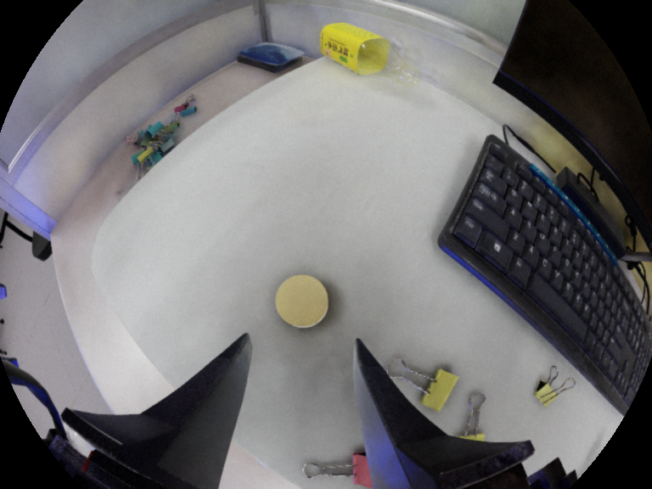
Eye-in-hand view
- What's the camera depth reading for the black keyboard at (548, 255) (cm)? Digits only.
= 13.7
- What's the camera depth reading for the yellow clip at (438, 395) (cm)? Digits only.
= 11.8
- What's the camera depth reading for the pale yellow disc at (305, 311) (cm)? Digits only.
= 13.6
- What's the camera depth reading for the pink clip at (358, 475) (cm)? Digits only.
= 9.9
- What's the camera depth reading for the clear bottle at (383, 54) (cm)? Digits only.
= 21.3
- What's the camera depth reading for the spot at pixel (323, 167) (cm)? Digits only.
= 19.4
